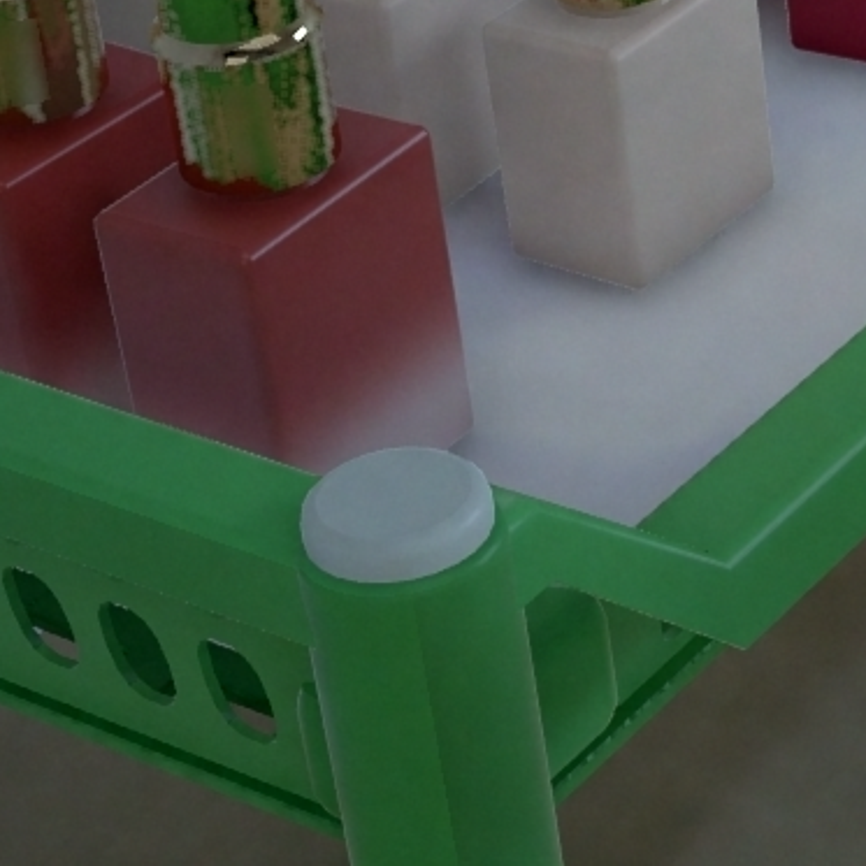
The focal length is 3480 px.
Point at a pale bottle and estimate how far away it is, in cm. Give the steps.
Location: (630, 149)
Endpoints: (618, 9), (656, 278)
Span in the image = sqrt((656 - 618)**2 + (278 - 9)**2) = 272 px
Actual span ~ 3.3 cm
Depth = focal length * actual span / span in the image = 3480 * 3.3 / 272 = 42.2 cm
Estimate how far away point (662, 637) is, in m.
0.35
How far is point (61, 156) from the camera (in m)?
0.38
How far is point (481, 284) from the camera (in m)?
0.42
